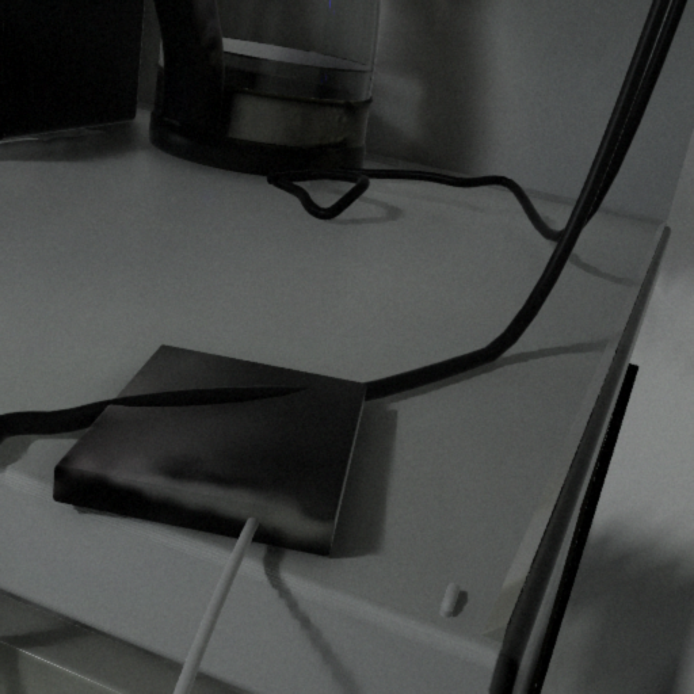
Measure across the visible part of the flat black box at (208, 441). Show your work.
Real size ≈ 7.0 cm
Edge pixels: (96, 419), (348, 470)
Size in pixels = √((348 - 96)² + (470 - 419)²) = 257 px
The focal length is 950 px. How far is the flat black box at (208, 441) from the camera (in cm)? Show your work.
Distance from the camera = focal length × real size / size in pixels = 950 × 7.0 / 257 = 25.9 cm
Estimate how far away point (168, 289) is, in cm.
40.1
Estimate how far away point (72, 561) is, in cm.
24.5
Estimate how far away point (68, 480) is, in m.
0.23
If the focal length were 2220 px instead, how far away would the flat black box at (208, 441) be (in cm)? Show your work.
Distance from the camera = focal length × real size / size in pixels = 2220 × 7.0 / 257 = 60.5 cm
